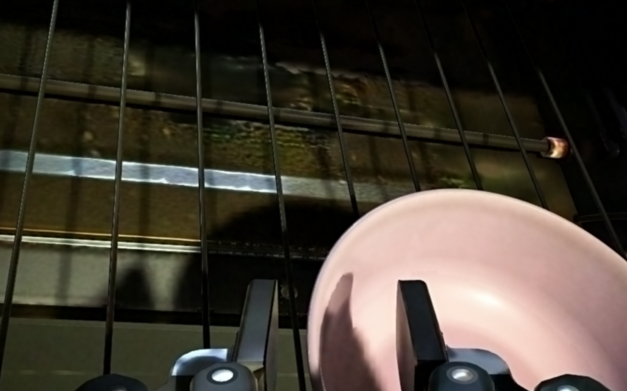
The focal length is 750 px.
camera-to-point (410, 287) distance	17.6 centimetres.
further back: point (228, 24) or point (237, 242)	Point (228, 24).
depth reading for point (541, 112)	43.6 centimetres.
